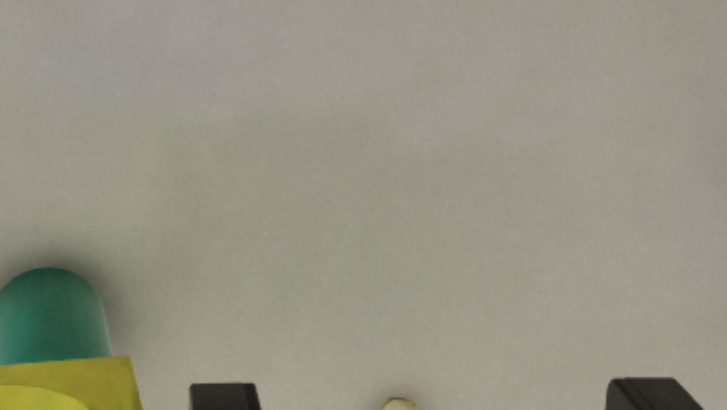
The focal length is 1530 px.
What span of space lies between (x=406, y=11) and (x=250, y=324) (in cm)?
8.7

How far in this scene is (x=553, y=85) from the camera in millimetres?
385

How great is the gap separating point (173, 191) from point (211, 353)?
4.4 cm

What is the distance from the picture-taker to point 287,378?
392 millimetres

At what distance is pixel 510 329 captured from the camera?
1.320ft

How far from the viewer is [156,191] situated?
0.369 meters

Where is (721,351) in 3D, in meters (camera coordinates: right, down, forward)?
(0.094, 0.039, 0.419)

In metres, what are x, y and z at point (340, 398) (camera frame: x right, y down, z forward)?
(-0.006, 0.050, 0.397)

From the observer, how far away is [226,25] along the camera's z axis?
361 millimetres

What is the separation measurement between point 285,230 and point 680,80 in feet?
0.346

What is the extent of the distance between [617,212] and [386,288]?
6.2 cm

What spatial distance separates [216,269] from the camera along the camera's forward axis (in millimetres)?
379

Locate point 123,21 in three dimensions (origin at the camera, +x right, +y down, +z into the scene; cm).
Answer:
(-5.6, -4.3, 35.5)

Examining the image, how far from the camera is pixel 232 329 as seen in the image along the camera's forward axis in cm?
38.4

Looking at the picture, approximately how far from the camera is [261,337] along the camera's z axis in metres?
0.387

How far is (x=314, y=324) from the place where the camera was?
38.9cm
